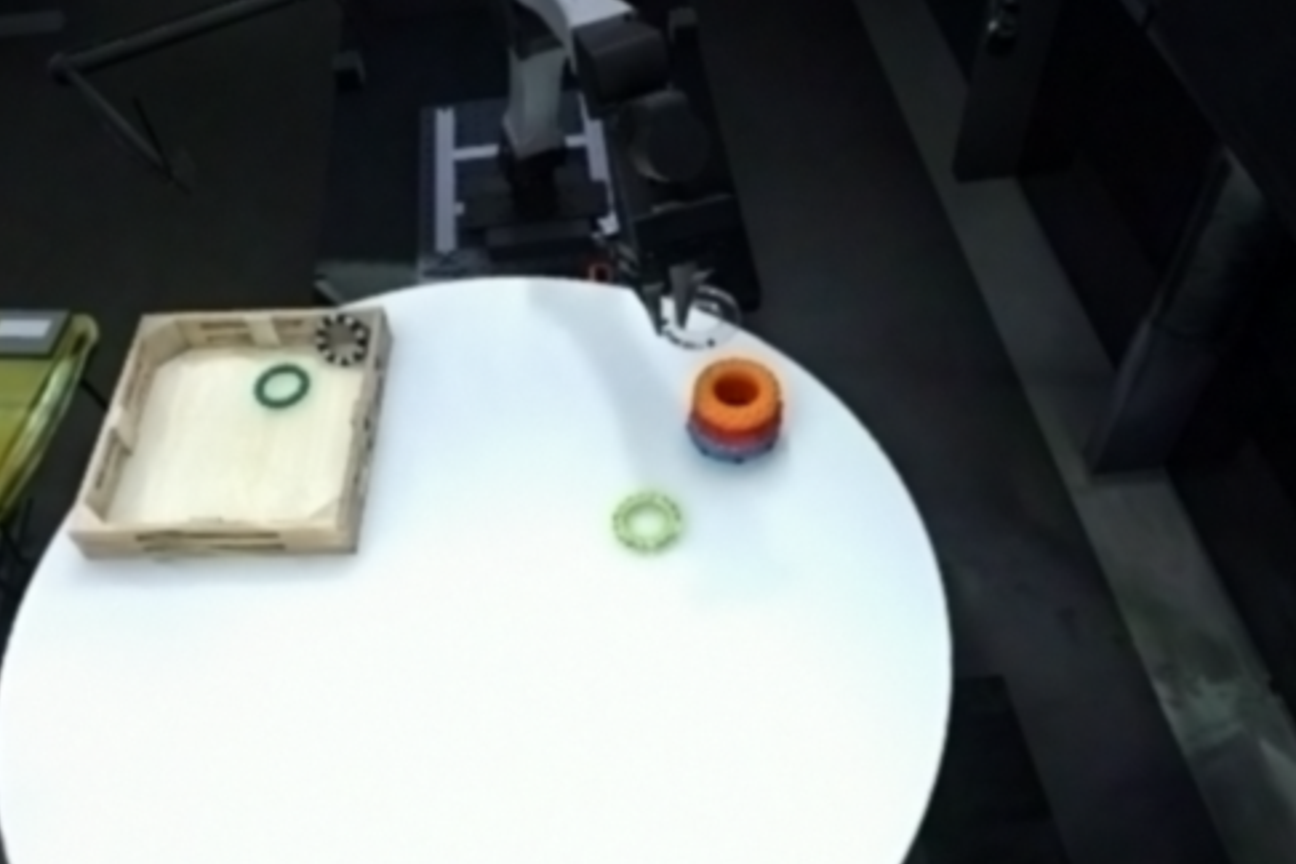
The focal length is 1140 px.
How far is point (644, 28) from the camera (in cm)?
99.6
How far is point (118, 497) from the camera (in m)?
1.210
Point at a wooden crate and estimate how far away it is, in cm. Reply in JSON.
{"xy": [180, 396], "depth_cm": 129.2}
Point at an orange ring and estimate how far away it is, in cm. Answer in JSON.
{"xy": [769, 393], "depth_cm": 114.0}
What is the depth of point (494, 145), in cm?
166.3
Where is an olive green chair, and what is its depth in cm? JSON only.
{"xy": [12, 428], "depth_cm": 170.7}
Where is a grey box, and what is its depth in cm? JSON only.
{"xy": [1, 334], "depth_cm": 181.1}
